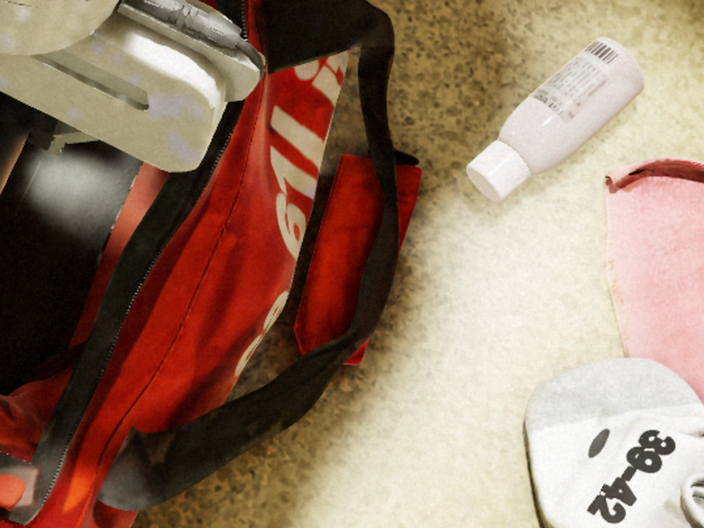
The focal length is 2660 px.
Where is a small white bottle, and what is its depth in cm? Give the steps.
Position in the image: (547, 143)
Endpoints: (518, 154), (630, 54)
Span in the image = √((630 − 518)² + (154 − 54)²) = 150 px
Physical span ≈ 7.4 cm
Depth = focal length × physical span ÷ span in the image = 2660 × 7.4 ÷ 150 = 131.2 cm
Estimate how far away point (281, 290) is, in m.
1.242
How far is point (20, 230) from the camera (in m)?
1.286
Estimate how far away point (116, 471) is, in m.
1.179
